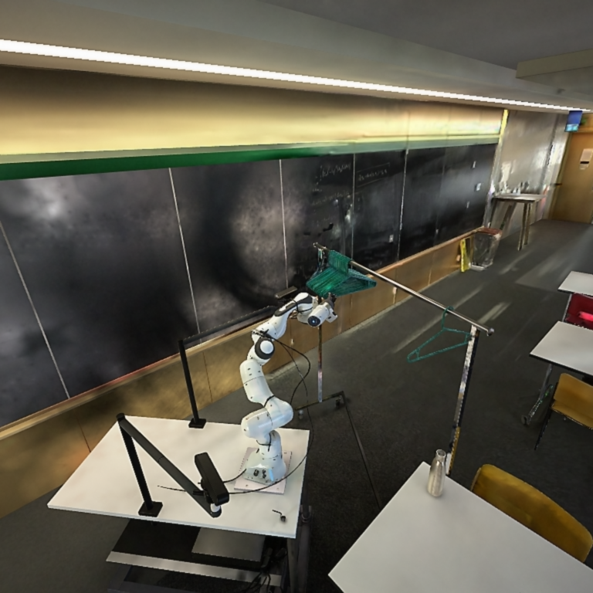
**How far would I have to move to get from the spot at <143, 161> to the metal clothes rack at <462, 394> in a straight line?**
around 241 cm

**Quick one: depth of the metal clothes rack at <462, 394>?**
around 151 cm

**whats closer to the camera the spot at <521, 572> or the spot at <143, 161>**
the spot at <521, 572>

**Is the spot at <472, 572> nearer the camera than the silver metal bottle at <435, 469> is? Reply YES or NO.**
YES

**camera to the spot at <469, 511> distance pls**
around 154 cm

